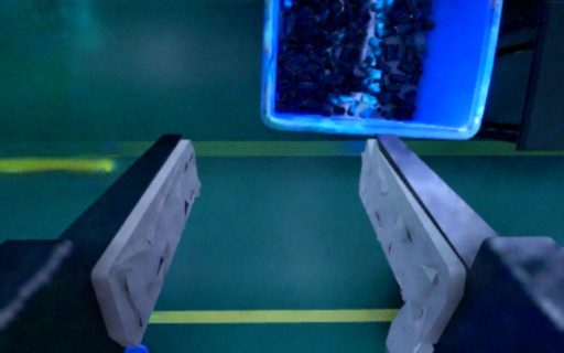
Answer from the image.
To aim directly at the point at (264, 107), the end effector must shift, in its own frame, down.
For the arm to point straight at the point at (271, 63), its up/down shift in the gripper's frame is 5.7 centimetres down.
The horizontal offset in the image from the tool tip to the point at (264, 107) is 2.3 centimetres left.
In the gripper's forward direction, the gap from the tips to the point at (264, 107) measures 41.7 centimetres.
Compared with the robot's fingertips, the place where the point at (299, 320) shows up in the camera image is lower.
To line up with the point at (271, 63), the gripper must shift left.
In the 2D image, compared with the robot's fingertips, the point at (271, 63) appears higher.
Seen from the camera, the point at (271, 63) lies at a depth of 48.3 centimetres.
